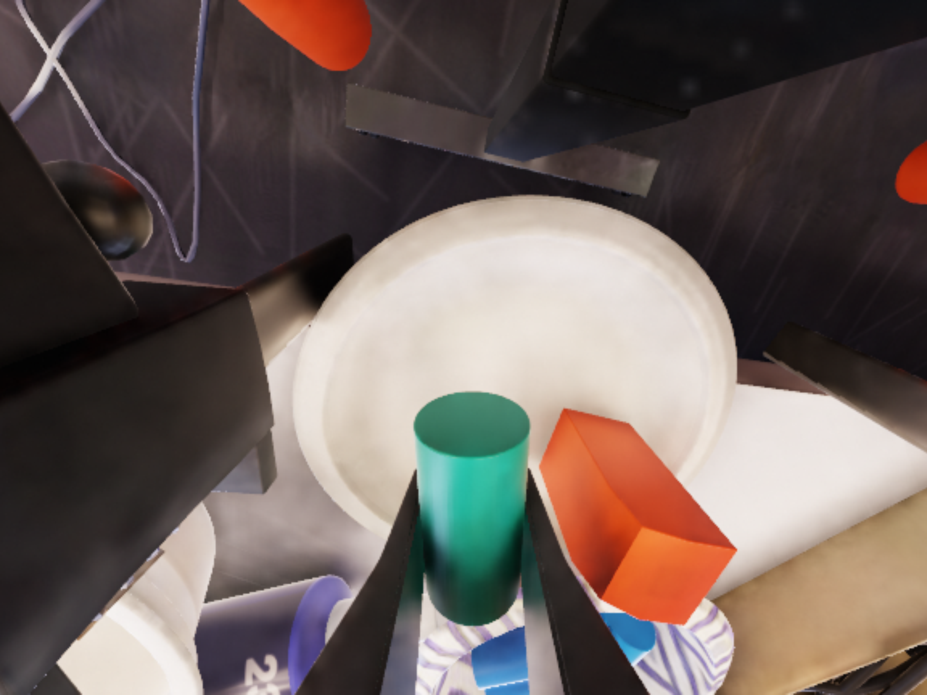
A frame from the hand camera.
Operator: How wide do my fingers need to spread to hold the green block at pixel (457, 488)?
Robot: Roughly 0.026 m
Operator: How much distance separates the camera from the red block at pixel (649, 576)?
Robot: Roughly 0.093 m
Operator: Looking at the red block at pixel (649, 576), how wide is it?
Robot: Roughly 0.042 m
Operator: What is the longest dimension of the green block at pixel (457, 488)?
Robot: Roughly 0.064 m
